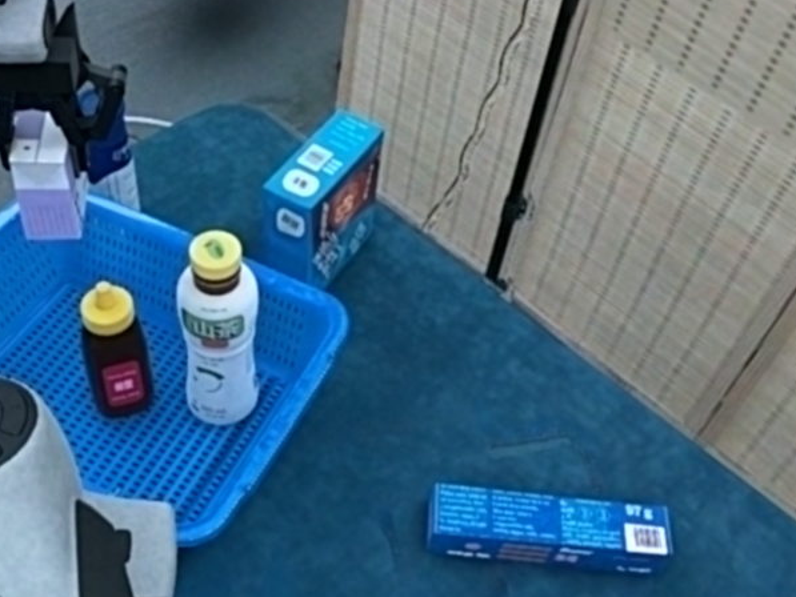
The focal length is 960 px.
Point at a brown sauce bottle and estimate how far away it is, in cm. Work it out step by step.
Pixel: (108, 380)
Edges: (85, 374), (151, 362)
Size in the image = √((151 - 85)² + (374 - 362)²) = 67 px
True size ≈ 5.6 cm
Depth = focal length × true size / size in the image = 960 × 5.6 / 67 = 80.2 cm
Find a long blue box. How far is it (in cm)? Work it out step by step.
Pixel: (587, 536)
Edges: (428, 517), (670, 543)
Size in the image = √((670 - 428)² + (543 - 517)²) = 243 px
True size ≈ 21.8 cm
Depth = focal length × true size / size in the image = 960 × 21.8 / 243 = 86.1 cm
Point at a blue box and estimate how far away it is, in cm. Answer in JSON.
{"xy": [340, 167], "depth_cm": 93.4}
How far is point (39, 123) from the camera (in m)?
0.743
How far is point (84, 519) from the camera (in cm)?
47.3
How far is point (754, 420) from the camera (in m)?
1.618
